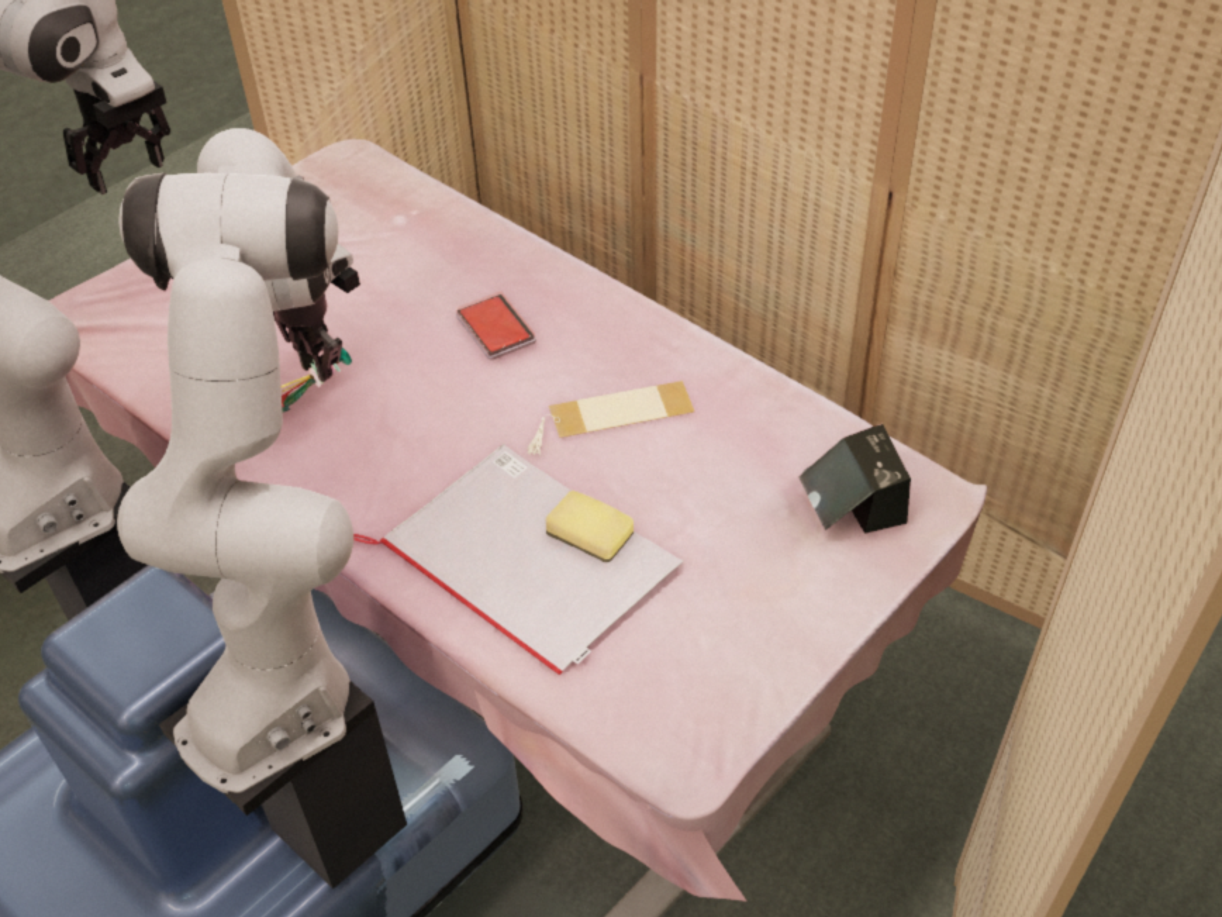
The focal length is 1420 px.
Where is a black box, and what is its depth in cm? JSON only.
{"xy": [879, 475], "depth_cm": 199.5}
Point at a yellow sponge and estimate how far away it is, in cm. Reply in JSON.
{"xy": [573, 526], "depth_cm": 198.7}
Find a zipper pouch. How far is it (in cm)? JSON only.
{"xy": [463, 526], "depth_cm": 202.7}
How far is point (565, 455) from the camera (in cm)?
212.2
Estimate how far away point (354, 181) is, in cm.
252.5
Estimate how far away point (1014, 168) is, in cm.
212.5
